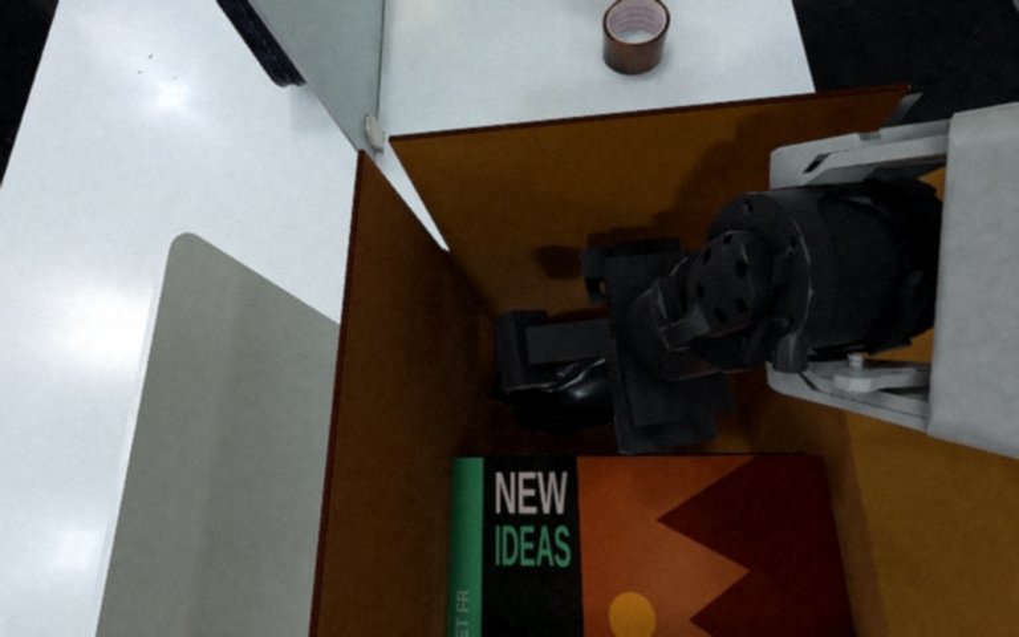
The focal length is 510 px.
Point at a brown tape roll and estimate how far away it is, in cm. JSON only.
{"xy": [640, 13], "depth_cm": 69.4}
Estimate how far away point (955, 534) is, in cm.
27.2
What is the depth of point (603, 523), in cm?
37.1
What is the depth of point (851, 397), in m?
0.17
